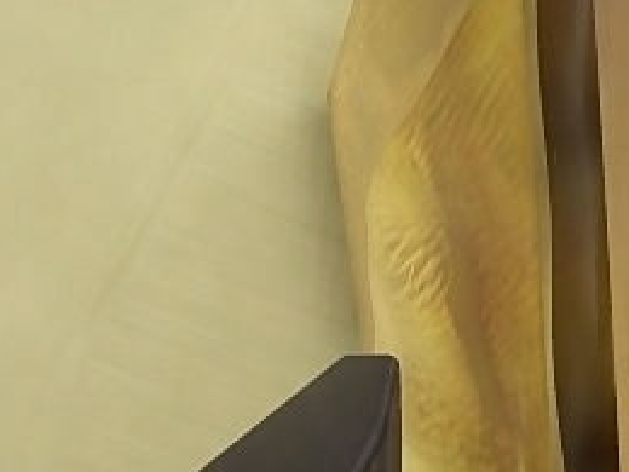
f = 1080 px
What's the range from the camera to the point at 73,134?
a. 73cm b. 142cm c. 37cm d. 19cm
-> d
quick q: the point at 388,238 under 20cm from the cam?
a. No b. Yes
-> b
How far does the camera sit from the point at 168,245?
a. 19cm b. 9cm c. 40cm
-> a
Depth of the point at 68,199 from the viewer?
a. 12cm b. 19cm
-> b
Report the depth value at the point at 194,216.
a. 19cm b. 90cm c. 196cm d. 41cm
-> a
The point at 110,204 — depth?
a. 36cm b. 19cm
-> b
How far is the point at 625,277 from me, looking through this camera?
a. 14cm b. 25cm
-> a
